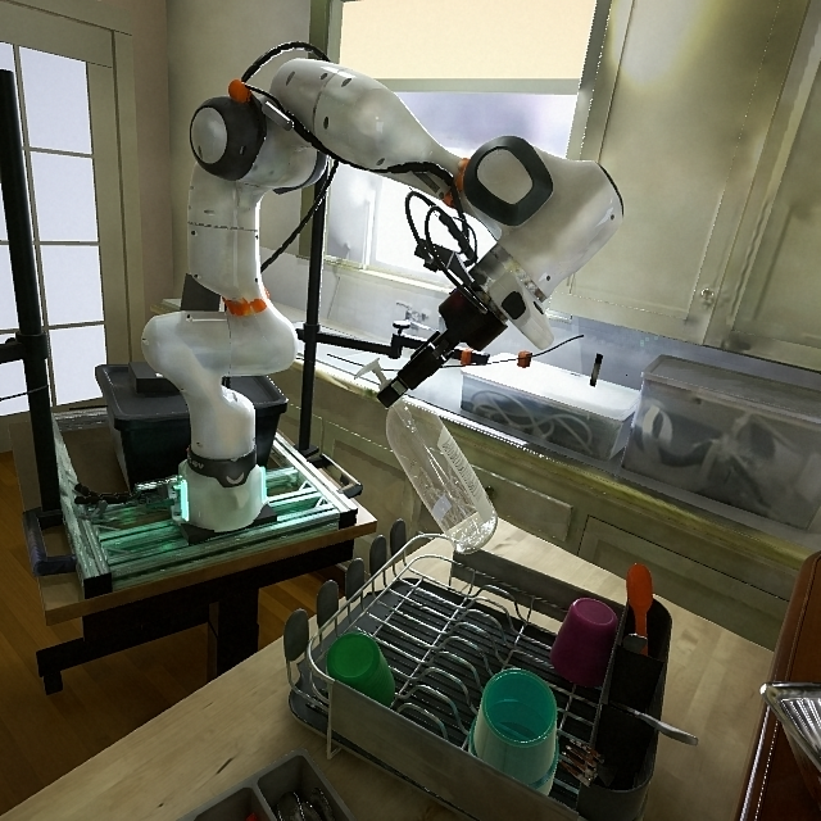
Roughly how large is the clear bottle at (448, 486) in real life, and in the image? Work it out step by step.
Real size ≈ 20.9 cm
Endpoints: (396, 400), (484, 546)
Size in the image = sqrt((484 - 396)^2 + (546 - 400)^2) = 170 px
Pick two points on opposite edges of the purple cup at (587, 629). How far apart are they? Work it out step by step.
Real size ≈ 10.2 cm
Endpoints: (573, 682), (595, 600)
Size in the image = sqrt((595 - 573)^2 + (682 - 600)^2) = 85 px
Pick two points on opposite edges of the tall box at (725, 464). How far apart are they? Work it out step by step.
Real size ≈ 24.5 cm
Endpoints: (716, 501), (742, 404)
Size in the image = sqrt((742 - 716)^2 + (501 - 404)^2) = 100 px
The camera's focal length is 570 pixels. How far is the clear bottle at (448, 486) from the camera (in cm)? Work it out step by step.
Distance from the camera = focal length * real size / size in the image = 570 * 20.9 / 170 = 70.1 cm
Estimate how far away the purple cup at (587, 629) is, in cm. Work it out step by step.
Distance from the camera = focal length * real size / size in the image = 570 * 10.2 / 85 = 68.4 cm
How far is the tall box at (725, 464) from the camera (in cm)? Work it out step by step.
Distance from the camera = focal length * real size / size in the image = 570 * 24.5 / 100 = 139.7 cm
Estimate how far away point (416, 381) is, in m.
0.662
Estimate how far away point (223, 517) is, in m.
1.039
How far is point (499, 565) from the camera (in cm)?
82.6
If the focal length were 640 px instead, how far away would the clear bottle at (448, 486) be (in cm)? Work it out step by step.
Distance from the camera = focal length * real size / size in the image = 640 * 20.9 / 170 = 78.7 cm
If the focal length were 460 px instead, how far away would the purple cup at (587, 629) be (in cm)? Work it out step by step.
Distance from the camera = focal length * real size / size in the image = 460 * 10.2 / 85 = 55.2 cm
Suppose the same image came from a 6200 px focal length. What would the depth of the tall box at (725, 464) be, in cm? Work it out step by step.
Distance from the camera = focal length * real size / size in the image = 6200 * 24.5 / 100 = 1519.0 cm
